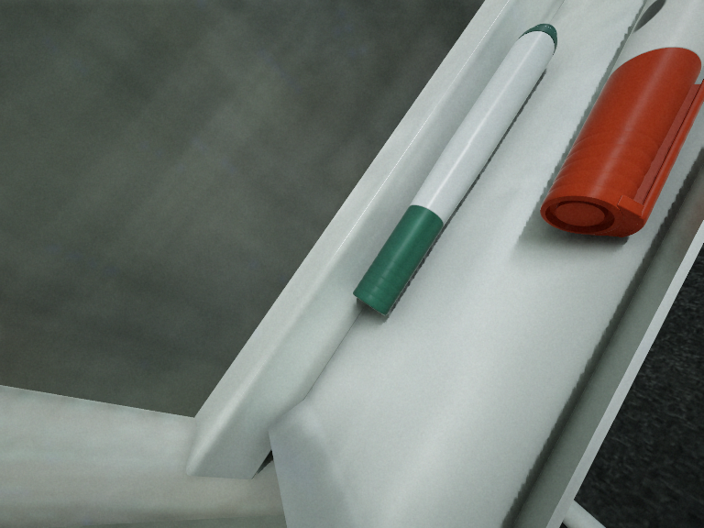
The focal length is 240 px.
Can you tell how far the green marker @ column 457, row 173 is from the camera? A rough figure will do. 9 cm
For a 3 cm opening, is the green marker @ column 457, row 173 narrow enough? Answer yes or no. yes
